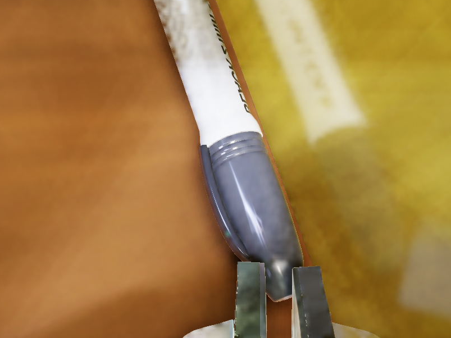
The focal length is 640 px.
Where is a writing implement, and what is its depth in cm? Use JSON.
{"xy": [217, 92], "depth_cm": 18.9}
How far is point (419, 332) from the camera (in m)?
0.166
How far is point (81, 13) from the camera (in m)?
0.199
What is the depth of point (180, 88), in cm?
20.5
